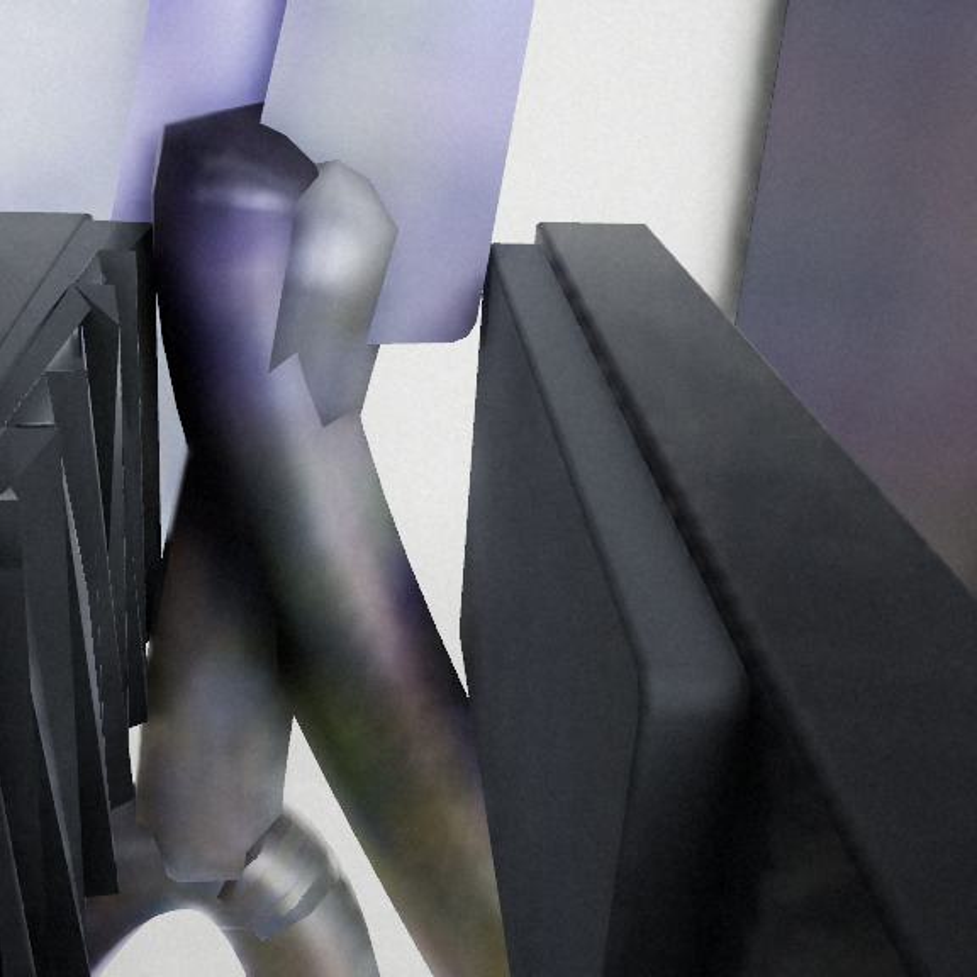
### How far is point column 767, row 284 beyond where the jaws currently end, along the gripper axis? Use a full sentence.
To be level with point column 767, row 284, the gripper must still advance 0.084 m.

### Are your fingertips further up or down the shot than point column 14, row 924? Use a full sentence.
In the shot, the fingertips appear further up.

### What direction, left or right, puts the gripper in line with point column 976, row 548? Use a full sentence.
To line up with point column 976, row 548, the gripper must shift right.

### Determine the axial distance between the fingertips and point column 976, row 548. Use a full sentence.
In the gripper's forward direction, the gap from the tips to point column 976, row 548 measures 0.078 m.

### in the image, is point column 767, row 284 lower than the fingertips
No.

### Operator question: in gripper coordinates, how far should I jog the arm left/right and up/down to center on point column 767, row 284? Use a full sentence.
To center point column 767, row 284 on the tool axis, the gripper moves 0.054 m right and 0.016 m down.

